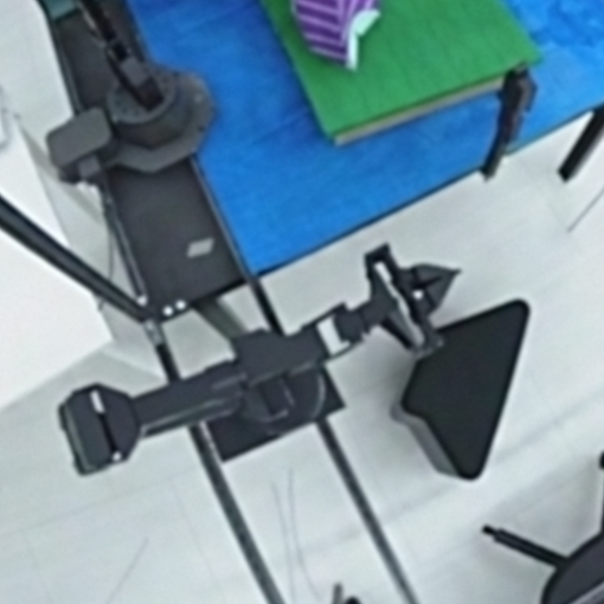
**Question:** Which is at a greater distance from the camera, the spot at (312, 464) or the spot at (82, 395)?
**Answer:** I think the spot at (312, 464).

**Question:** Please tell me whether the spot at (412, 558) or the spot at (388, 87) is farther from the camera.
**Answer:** The spot at (412, 558) is the more distant one.

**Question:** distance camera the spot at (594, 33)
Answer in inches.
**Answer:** Roughly 36.5 in from the viewpoint.

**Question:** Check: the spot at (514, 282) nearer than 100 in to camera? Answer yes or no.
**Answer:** Yes.

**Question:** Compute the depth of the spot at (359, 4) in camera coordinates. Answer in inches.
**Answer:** The camera is 33.4 in from the spot at (359, 4).

